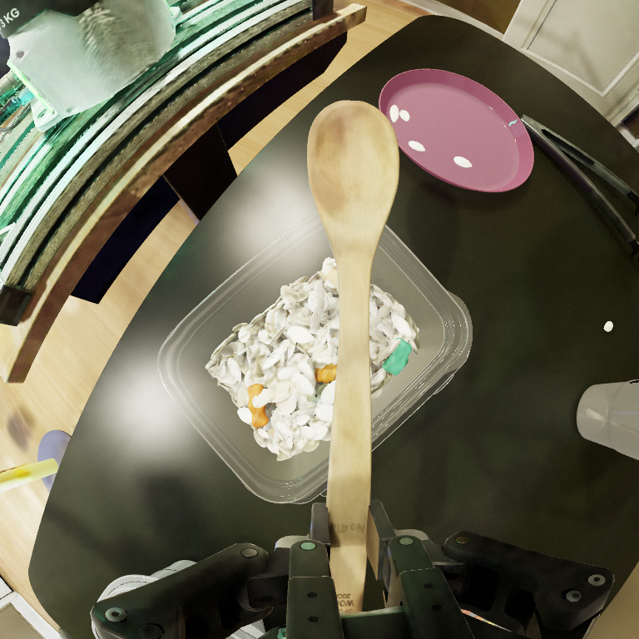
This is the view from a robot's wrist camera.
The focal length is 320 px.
The purple plate at (439, 101) sits 29.4 centimeters from the camera.
Measured in 3D, the distance from the spot at (337, 30) to the purple plate at (439, 101) is 15.8 centimeters.
The spot at (167, 47) and the wooden spoon at (363, 165) are 23.0 centimeters apart.
The photo places the spot at (173, 261) at a depth of 26.7 centimeters.
The scene depth at the wooden spoon at (363, 165) is 14.5 centimeters.
In terms of distance to the camera, between the spot at (337, 30) and the spot at (248, 590) the larger belongs to the spot at (337, 30).
The camera is separated from the spot at (59, 374) by 96.0 centimeters.
Between the spot at (312, 569) and the spot at (279, 143), the one that lies farther from the camera is the spot at (279, 143).
